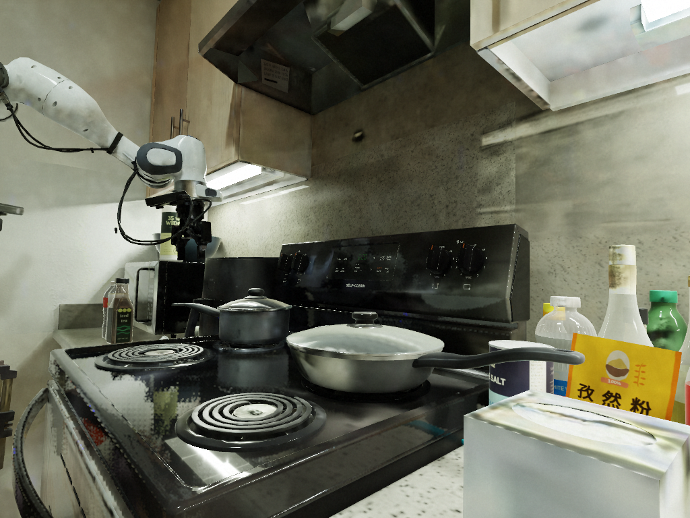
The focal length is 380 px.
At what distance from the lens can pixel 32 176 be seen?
1.49 m

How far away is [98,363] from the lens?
2.417 feet

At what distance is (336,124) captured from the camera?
1254mm

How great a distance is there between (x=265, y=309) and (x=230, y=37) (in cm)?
72.6

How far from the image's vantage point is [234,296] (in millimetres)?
1157

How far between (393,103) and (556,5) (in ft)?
2.02

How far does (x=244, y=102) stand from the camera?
1.17 m

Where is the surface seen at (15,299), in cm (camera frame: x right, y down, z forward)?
(-126.0, 15.6, 145.2)

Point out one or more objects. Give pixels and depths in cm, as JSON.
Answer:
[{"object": "dark grey pot", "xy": [259, 324], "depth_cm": 92.2}, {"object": "frying pan", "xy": [323, 371], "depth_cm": 54.9}]

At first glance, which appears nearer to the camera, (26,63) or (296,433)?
(296,433)

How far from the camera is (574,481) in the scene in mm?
226

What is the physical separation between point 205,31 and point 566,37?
1213mm

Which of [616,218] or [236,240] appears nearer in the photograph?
[616,218]

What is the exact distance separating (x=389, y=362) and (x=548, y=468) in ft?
0.98

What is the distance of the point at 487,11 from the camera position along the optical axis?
555 millimetres

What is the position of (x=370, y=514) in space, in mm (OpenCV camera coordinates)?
(25, 251, 373)

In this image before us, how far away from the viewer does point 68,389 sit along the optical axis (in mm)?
624
